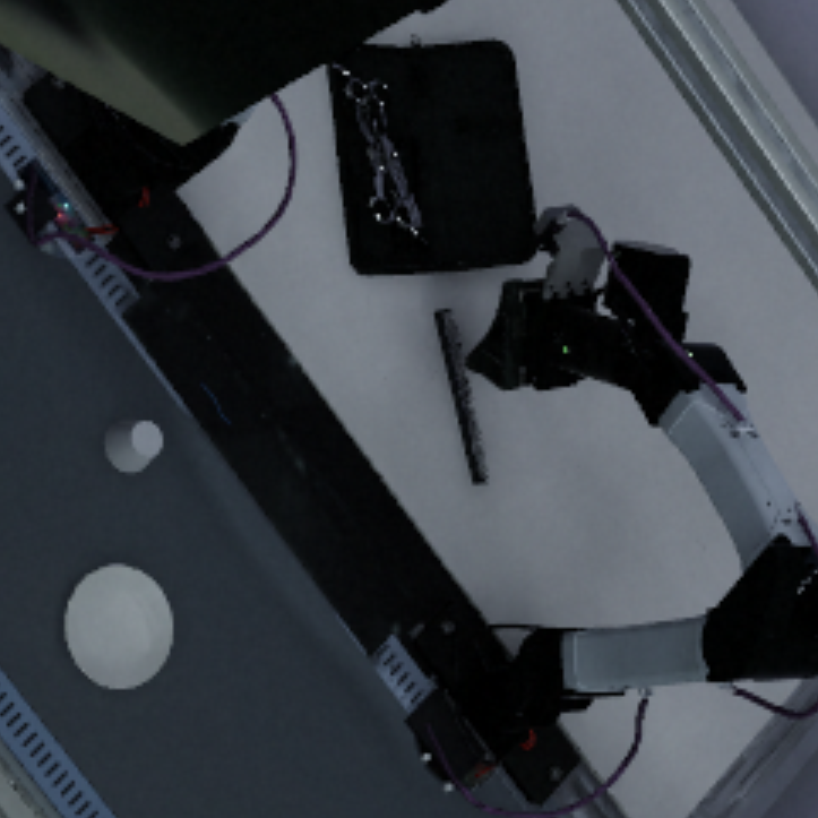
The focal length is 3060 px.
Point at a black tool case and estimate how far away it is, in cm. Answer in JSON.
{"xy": [463, 123], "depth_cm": 293.3}
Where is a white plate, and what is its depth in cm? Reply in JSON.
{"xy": [137, 626], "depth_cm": 267.0}
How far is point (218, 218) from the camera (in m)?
2.798
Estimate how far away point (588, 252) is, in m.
2.732
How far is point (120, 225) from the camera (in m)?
2.724
